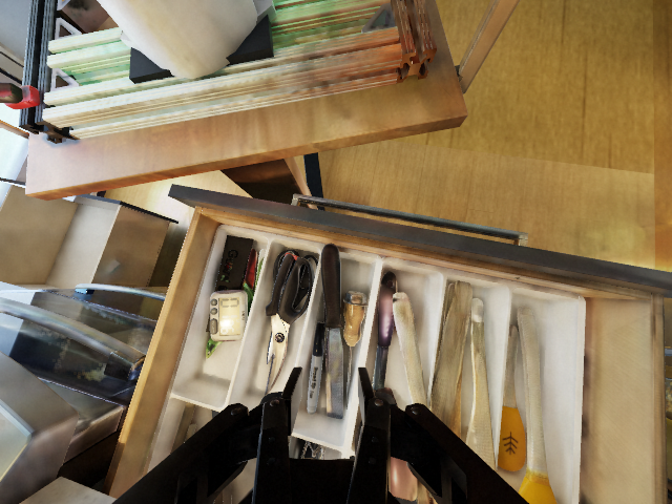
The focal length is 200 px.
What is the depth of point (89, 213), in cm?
115.7
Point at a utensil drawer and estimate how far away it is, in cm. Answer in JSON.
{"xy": [639, 428], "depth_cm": 22.2}
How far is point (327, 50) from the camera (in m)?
0.223
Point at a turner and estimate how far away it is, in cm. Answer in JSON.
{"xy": [383, 353], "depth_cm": 32.0}
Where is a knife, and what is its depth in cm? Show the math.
Location: (334, 361)
Edges: (329, 242), (335, 417)
Apparent size = sqrt((335 - 329)^2 + (417 - 242)^2) = 175 px
Physical size: about 28.1 cm
Depth = focal length * physical size / apparent size = 200 * 28.1 / 175 = 32.1 cm
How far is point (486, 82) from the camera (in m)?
1.200
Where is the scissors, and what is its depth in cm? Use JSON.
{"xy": [288, 314], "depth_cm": 32.4}
